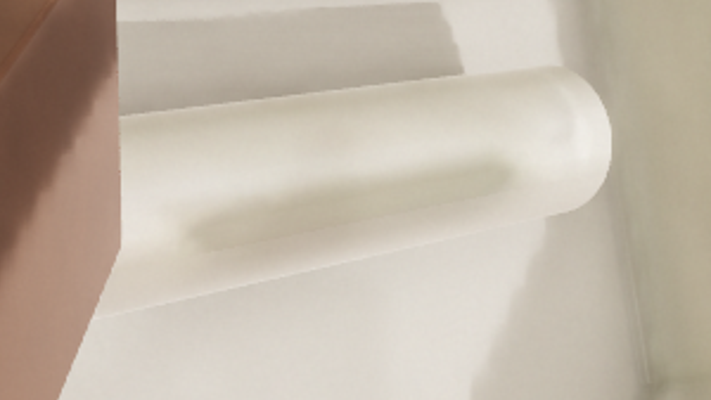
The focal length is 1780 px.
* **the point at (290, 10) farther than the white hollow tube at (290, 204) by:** 47 mm.
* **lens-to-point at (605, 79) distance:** 352 mm.
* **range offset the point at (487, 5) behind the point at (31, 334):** 251 mm.
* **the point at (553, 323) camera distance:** 329 mm.
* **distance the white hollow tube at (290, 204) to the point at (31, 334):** 167 mm.
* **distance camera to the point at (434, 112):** 277 mm.
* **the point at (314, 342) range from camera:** 286 mm.
